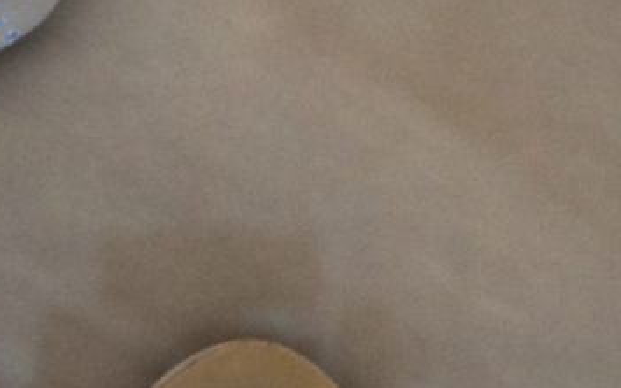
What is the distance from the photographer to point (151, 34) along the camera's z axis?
7.86 inches

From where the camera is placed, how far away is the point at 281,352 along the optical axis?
0.17 metres

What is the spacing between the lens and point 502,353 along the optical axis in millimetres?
203

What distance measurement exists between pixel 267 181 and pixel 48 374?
5.9 centimetres

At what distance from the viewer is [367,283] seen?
20.1cm

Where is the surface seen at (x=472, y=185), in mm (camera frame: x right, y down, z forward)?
(33, -2, 204)

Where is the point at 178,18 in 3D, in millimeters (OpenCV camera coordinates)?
(-27, -36, 200)

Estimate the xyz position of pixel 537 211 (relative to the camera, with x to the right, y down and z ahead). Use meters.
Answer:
(0.046, 0.004, 0.205)

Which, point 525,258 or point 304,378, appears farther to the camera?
point 525,258

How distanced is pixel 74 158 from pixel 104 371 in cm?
4.3

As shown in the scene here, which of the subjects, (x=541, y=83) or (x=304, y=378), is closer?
(x=304, y=378)

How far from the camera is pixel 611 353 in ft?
0.67

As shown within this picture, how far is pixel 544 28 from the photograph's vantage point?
20.8 centimetres

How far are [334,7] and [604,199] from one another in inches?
2.65

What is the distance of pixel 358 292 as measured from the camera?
7.90 inches

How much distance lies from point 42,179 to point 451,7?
0.09 m

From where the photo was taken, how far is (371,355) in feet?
0.66

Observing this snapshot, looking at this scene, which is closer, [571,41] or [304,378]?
[304,378]

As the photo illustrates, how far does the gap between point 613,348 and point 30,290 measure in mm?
118

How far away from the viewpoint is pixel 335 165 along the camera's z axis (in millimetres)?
202

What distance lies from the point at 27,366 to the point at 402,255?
0.259ft
